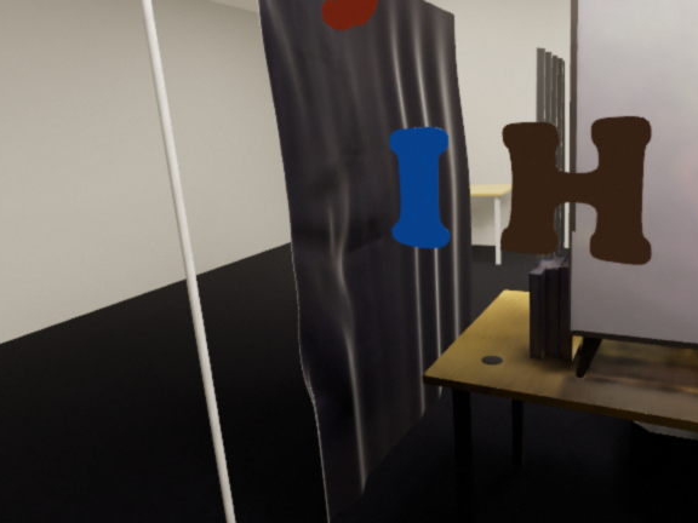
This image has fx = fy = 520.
is pixel column 497, row 503 behind the book @ column 537, row 286 depth-wise
=> yes
What's the z-distance of pixel column 618, row 453 from the camera? Report lengths in m. Tell me briefly.
=> Approximately 2.17 m.
Distance, pixel column 497, row 503 to the book @ column 537, row 286? Report lengths in m. Tell me briefly.
=> Roughly 1.02 m in a straight line.
What's the distance from my viewpoint to pixel column 496, row 463? Report lengths in m. Tell me briefly.
=> Roughly 2.20 m.
please estimate depth for pixel column 445, row 473
Report lengths in m. Tell me briefly.
=> Approximately 2.16 m.
depth of pixel column 651, row 469
Report lengths in m. Tell me briefly.
=> Somewhere near 1.92 m.
